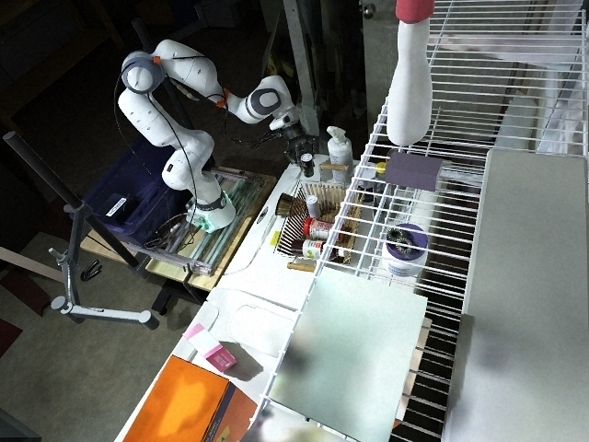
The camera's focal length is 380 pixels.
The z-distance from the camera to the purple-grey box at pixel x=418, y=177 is 53 cm.
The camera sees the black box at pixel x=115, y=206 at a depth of 157 cm.
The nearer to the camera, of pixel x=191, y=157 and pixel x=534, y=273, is pixel x=534, y=273.
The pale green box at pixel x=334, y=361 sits 39 cm from the camera.
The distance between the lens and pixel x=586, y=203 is 47 cm.
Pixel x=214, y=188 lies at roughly 148 cm from the camera.
